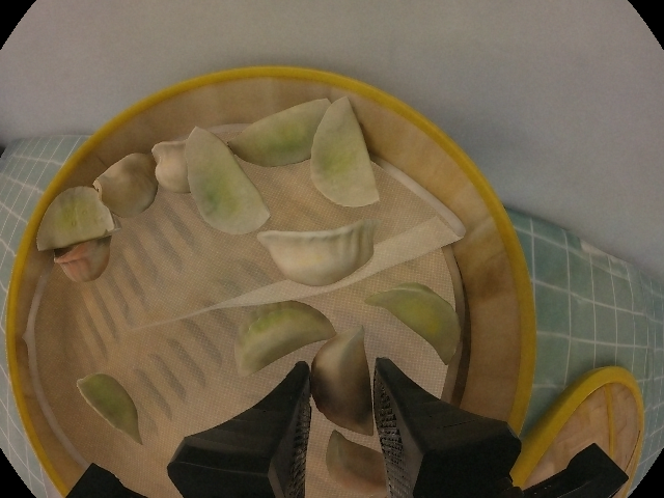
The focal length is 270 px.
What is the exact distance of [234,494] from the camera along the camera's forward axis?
34mm

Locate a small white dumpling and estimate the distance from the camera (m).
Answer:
(131,191), 0.120 m

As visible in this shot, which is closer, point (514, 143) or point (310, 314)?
point (310, 314)

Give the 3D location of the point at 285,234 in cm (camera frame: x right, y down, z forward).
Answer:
(-1.9, -0.6, 10.6)

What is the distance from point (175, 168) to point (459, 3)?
16.1 cm

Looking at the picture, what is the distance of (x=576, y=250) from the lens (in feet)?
0.57

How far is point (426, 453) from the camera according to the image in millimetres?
37

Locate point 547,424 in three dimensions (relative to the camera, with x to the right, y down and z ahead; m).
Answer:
(0.145, 0.118, 0.109)

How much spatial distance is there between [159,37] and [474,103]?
196mm

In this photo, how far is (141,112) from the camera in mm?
116

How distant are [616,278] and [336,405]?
1.047 feet

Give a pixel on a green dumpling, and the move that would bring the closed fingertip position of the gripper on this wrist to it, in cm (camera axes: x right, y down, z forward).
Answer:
(332, 140), offset (-0.3, -11.3, 2.8)

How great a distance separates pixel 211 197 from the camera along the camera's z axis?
12.3 centimetres

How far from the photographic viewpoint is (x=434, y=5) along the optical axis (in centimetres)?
7.7

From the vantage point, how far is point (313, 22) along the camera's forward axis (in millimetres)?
98

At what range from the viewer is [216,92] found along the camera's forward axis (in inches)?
5.13

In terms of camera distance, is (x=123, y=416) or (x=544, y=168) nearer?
(x=123, y=416)

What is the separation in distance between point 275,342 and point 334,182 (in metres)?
0.08

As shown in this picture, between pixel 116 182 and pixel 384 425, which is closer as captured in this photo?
pixel 384 425
